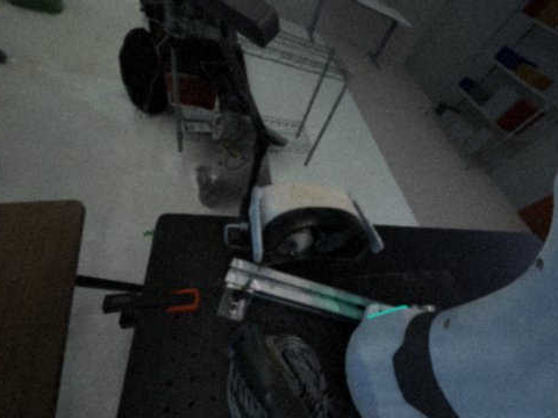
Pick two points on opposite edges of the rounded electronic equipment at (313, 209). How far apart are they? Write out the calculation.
True span: about 12.6 cm
Edges: (311, 183), (318, 258)
Span in pixels = sqrt((318 - 311)^2 + (258 - 183)^2) = 75 px
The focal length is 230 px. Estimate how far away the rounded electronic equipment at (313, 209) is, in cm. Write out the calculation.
Depth = focal length * true span / span in pixels = 230 * 12.6 / 75 = 38.6 cm
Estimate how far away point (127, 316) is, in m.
0.348
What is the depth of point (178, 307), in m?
0.318
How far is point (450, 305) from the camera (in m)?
0.500
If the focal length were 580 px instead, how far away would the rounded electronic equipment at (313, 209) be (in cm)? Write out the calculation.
Depth = focal length * true span / span in pixels = 580 * 12.6 / 75 = 97.4 cm
